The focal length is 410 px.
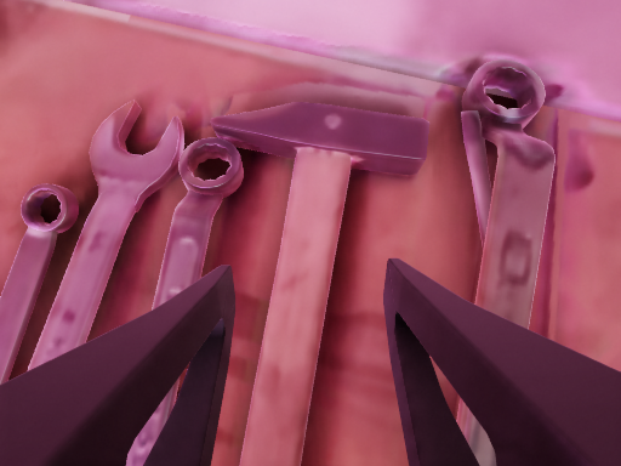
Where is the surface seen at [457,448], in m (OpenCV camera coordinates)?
(0.029, 0.043, 0.080)

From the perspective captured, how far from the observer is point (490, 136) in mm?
152

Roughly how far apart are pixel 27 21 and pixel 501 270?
23.6 cm

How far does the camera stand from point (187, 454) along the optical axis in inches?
3.25

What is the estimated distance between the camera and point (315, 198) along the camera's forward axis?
0.155m

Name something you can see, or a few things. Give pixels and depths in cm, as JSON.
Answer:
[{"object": "long ring spanner", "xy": [514, 256], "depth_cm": 13.0}]

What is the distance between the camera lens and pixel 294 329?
0.143m

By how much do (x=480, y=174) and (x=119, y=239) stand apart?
5.65 inches

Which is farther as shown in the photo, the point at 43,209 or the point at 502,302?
the point at 43,209

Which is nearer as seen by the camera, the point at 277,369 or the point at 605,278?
the point at 277,369

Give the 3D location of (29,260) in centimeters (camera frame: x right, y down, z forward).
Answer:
(-11.0, 1.1, 15.9)

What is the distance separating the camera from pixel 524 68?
170 millimetres

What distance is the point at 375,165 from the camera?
6.56 inches

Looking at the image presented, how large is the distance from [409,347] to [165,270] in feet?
0.309

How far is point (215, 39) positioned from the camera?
19.0cm

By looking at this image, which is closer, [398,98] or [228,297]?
[228,297]

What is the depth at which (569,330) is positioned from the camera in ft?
0.517

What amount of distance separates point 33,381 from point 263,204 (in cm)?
12.6
